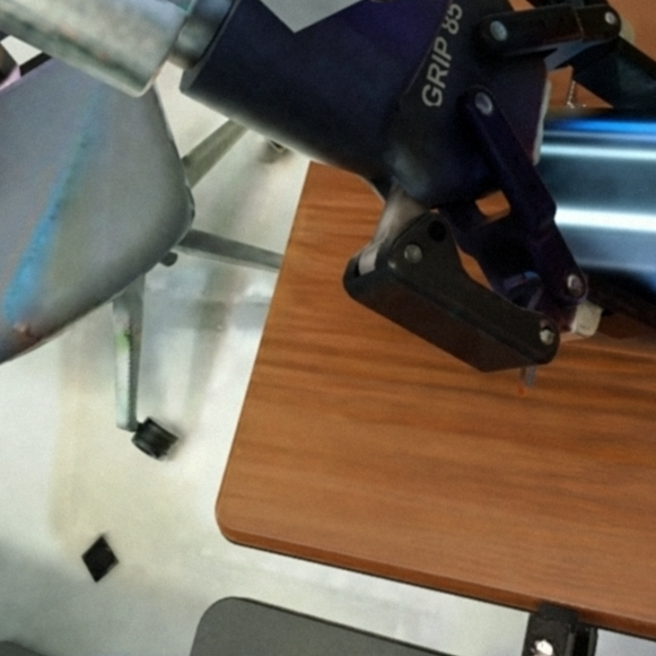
Operator: How far is the spot at pixel <348, 255> from me, looking through this camera?
Robot: 0.422 metres
Operator: Need to know if the spot at pixel <73, 57> is further from the camera than the spot at pixel <119, 417>. True or false?
Robot: false
Operator: Let me check the distance from the spot at pixel <2, 158> to the spot at pixel <525, 306>.
Robot: 0.995 metres
Operator: Say which is more distant from the camera: the spot at pixel <2, 158> or the spot at pixel <155, 439>.
Robot: the spot at pixel <155, 439>
Operator: I wonder if the spot at pixel <525, 306> is further away from the camera than the spot at pixel <200, 252>. True or false?
Robot: false
Operator: Calculate the distance from the spot at pixel <155, 439> to the spot at pixel <119, 417>.
Robot: 0.073 metres
